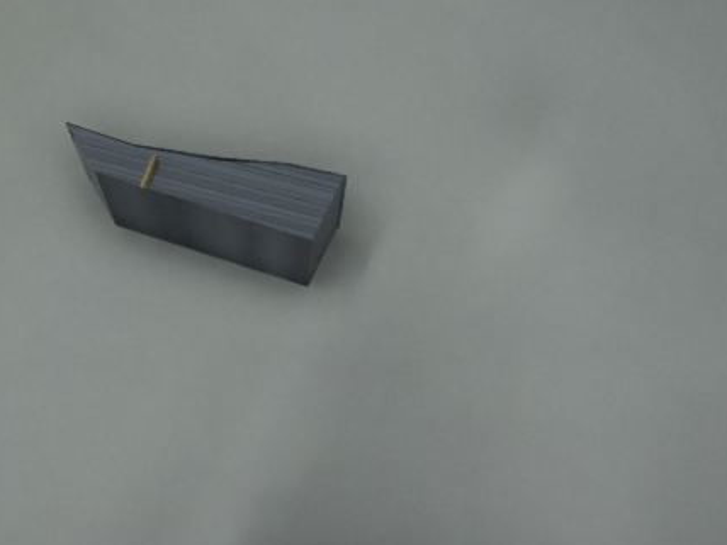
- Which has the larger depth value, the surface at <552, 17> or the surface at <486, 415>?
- the surface at <552, 17>
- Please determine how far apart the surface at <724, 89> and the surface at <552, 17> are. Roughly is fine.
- 0.04m
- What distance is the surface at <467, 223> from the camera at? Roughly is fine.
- 0.19m
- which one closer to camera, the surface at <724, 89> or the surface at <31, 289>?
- the surface at <31, 289>
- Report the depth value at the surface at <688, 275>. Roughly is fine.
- 0.19m
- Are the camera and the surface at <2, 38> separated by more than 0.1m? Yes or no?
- yes
